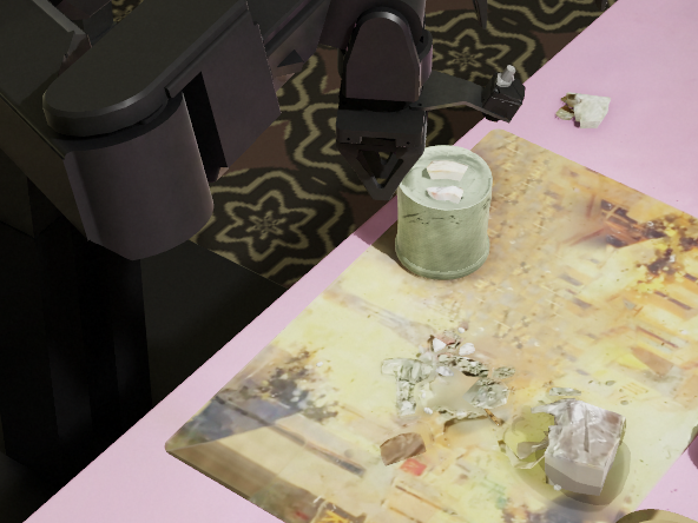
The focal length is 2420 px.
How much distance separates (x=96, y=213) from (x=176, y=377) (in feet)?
3.509

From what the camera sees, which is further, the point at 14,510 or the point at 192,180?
the point at 14,510

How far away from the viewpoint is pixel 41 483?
8.215 ft

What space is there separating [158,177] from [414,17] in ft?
0.954

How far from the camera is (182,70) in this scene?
1.571m

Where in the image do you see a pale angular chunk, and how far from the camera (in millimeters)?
[588,107], 2151 millimeters

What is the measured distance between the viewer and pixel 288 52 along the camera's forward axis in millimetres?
1702

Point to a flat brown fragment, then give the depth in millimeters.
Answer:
(399, 444), 1872 millimeters

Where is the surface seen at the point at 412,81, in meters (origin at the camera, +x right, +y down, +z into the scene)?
(0.046, -0.132, 1.781)

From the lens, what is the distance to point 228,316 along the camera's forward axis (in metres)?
2.684

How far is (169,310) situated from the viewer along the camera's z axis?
8.828ft

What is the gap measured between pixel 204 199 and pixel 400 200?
41.2 centimetres

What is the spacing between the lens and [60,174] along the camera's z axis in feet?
5.111

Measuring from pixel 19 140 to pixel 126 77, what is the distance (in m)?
0.113

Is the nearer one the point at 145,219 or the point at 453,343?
the point at 145,219

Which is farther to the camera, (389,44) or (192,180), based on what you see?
(389,44)

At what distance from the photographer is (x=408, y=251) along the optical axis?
2.003 m

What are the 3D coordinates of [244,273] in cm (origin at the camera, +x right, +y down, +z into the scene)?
(-11.8, 1.4, 273.4)

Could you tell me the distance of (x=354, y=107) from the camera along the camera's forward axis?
5.973 feet

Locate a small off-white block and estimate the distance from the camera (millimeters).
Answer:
[447, 171], 1981 millimeters
